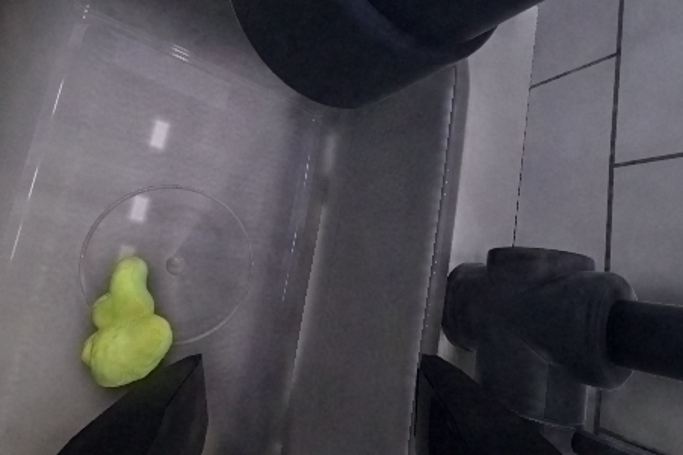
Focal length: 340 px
is it lined up with the green broccoli at 114,359 within 5cm or not
Yes or no?
No

How far ahead of the fingertips, along the gripper's axis, is the green broccoli at 114,359?
Around 2.0cm

Shift the hand to face point 458,100: how much over and up or down?
5.8cm right, 8.8cm up

Say whether I should move up or down, in my camera's view, to point at point 105,56.
Up

Determine if the end effector, advanced 4.7cm along its pointing direction, would still be short of point 248,340. Yes or no?
Yes

Does the TCP fall short of point 105,56 after 9.2cm along its heading? Yes or no?
No

How should I move, left or right, to get my gripper in line with point 248,340?
Left

